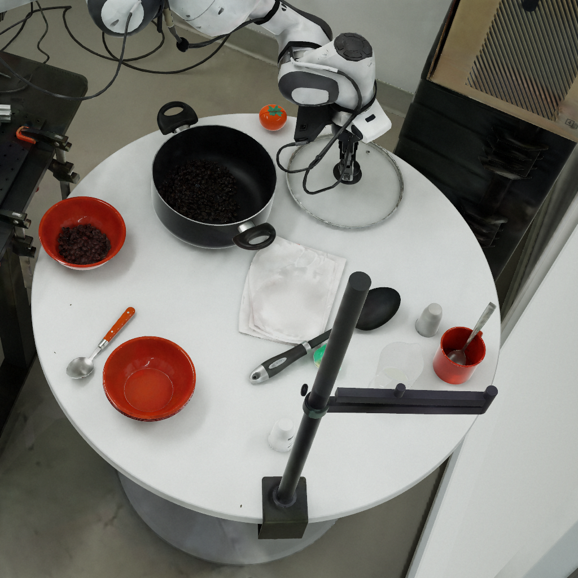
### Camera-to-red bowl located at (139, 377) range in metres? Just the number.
2.03

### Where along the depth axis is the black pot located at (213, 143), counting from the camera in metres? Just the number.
2.29

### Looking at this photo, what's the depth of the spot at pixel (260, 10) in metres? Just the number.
2.04

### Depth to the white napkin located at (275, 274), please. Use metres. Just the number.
2.20

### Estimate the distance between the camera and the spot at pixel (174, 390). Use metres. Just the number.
2.03

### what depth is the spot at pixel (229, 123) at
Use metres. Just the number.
2.39

